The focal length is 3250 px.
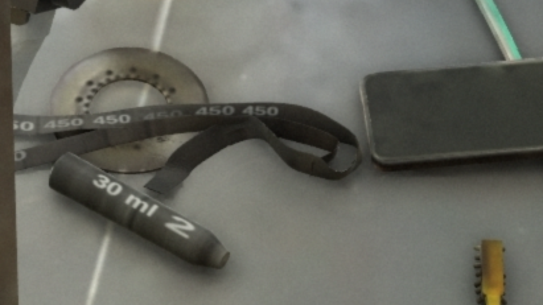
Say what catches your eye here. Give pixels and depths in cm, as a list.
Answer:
- metal ring disc (74, 79): 203.8 cm
- flat black slab (451, 134): 201.2 cm
- grey strap (111, 118): 201.4 cm

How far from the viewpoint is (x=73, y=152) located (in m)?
2.000

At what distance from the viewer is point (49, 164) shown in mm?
1999

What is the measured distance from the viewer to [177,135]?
2014mm

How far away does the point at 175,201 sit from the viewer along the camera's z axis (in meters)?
1.985

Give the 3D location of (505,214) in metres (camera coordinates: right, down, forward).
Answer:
(0.142, 0.038, 1.991)

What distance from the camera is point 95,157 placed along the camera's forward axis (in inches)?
78.75

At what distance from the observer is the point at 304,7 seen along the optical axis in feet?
6.849

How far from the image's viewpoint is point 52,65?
2.048 metres

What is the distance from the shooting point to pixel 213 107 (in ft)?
6.621
